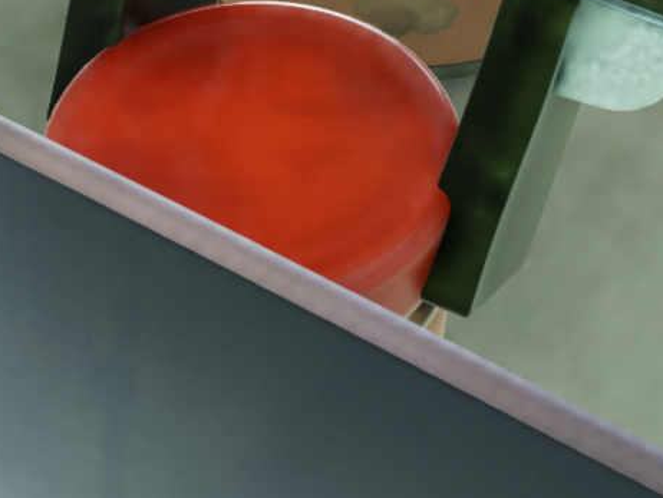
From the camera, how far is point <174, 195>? 141 millimeters.
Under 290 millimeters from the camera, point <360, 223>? Yep.
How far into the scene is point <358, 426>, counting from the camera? 70 millimeters.
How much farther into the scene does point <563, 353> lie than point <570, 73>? 66 millimeters.
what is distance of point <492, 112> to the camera 137 millimeters.
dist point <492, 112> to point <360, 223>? 17 millimeters.
